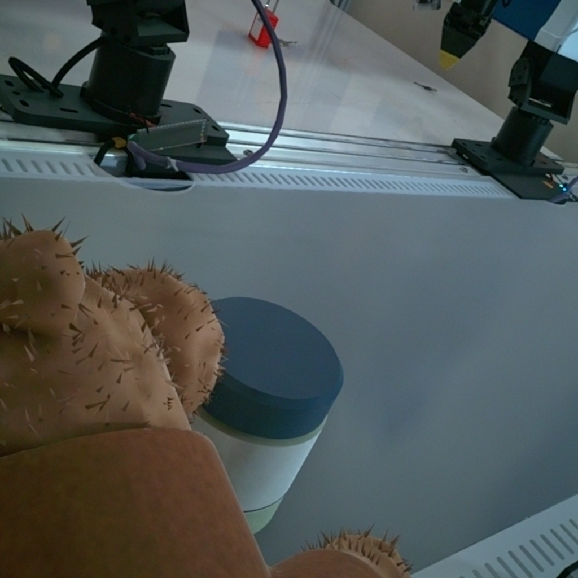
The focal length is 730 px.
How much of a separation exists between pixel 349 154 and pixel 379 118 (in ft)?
0.611

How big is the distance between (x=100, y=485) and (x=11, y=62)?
0.512 m

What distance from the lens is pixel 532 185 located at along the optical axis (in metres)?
0.987

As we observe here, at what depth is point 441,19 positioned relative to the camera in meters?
1.492

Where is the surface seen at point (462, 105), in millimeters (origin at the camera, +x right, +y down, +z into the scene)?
(302, -320, 1275)

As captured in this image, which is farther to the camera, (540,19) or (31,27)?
(540,19)

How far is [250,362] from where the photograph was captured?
0.293 m

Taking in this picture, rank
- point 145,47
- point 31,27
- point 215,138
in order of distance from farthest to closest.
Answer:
point 31,27 → point 215,138 → point 145,47

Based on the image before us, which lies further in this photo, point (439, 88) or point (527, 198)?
point (439, 88)

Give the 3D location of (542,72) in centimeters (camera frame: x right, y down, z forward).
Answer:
(33.1, -28.2, 95.4)

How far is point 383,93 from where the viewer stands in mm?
1132

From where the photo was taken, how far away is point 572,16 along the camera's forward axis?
36.83 inches

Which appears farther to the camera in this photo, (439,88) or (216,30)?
(439,88)

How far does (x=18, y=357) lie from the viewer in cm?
14.8

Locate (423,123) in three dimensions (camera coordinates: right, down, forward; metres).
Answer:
(0.198, -0.244, 1.077)

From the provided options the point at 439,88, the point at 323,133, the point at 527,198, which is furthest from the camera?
the point at 439,88

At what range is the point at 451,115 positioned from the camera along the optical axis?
1.184 meters

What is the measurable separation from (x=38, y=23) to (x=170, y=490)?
77.6 cm

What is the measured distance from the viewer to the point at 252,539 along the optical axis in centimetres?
15.8

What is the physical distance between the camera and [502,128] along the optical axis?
1011 millimetres

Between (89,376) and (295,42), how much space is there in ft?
3.497
